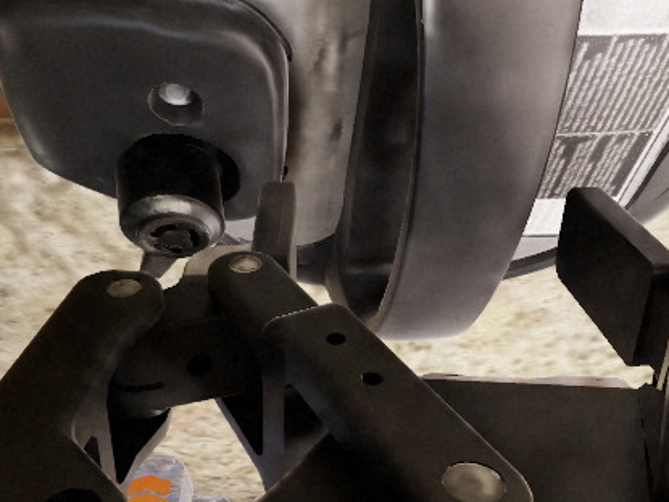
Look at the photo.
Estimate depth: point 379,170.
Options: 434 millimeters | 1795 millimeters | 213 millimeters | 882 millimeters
213 millimeters

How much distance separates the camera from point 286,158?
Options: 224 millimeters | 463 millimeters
224 millimeters

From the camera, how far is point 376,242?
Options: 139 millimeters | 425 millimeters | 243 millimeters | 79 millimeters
243 millimeters

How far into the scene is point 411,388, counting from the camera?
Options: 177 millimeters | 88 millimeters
88 millimeters

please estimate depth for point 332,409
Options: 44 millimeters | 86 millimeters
86 millimeters

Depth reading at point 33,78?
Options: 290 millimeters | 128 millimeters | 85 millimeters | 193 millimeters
193 millimeters

